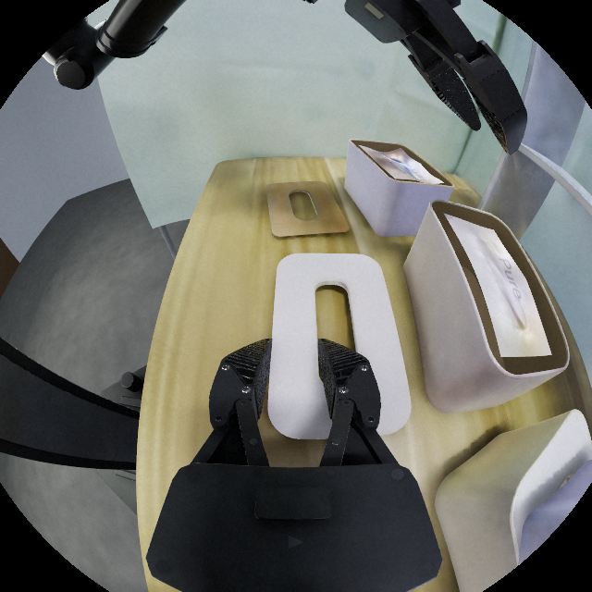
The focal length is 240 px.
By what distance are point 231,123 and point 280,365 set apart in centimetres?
45.2

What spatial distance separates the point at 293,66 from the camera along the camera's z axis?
11.08 inches

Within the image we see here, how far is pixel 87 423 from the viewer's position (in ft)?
0.86

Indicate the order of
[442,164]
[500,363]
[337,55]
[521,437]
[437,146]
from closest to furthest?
1. [521,437]
2. [500,363]
3. [337,55]
4. [437,146]
5. [442,164]

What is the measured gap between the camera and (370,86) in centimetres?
31.0

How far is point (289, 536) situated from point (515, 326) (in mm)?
186

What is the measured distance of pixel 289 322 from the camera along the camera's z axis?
198 millimetres

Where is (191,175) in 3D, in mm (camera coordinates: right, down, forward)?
(-242, -281, 476)

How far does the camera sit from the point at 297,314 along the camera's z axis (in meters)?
0.20

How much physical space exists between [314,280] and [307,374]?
3.53 inches

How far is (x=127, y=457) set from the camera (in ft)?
1.11

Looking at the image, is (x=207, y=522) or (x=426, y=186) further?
(x=426, y=186)

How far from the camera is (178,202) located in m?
0.54

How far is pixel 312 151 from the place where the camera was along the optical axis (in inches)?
17.03

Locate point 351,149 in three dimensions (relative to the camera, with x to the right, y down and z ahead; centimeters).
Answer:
(7.8, -20.8, 29.3)

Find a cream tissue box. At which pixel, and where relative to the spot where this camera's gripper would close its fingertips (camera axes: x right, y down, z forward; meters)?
(472, 350), offset (0.111, -0.003, -0.071)

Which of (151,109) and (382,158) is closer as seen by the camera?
(382,158)

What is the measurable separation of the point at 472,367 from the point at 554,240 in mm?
373
